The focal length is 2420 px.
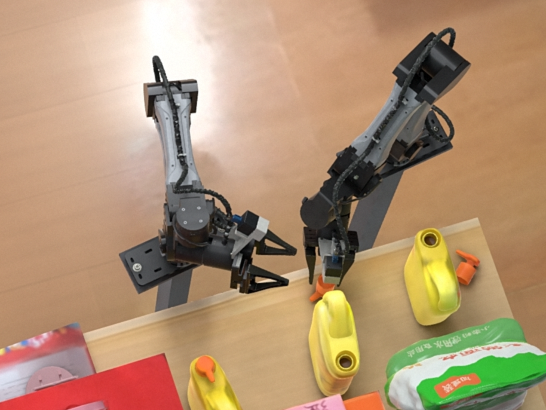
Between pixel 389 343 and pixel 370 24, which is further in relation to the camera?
pixel 370 24

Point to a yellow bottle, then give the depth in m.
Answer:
(340, 332), 4.301 m

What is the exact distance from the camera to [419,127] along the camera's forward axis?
4451mm

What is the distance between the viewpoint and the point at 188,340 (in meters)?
4.487

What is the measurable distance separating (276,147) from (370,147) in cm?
107.0

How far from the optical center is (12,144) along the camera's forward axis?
17.434ft

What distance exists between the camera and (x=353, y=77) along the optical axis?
5427mm

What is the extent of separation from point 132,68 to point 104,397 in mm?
1451

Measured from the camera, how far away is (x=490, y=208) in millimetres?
5358

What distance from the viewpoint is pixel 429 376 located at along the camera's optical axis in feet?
13.595

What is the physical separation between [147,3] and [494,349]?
5.190ft

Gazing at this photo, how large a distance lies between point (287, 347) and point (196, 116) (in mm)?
1003

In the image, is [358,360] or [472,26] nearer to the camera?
[358,360]

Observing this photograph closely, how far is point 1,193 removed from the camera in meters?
5.278

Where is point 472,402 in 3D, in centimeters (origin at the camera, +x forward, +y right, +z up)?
(416.6, 34.4, -34.0)

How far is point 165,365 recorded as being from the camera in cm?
410.5

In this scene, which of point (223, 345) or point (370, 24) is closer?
point (223, 345)

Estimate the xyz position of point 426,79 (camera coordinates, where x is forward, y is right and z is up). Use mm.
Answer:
(4314, 274, 224)
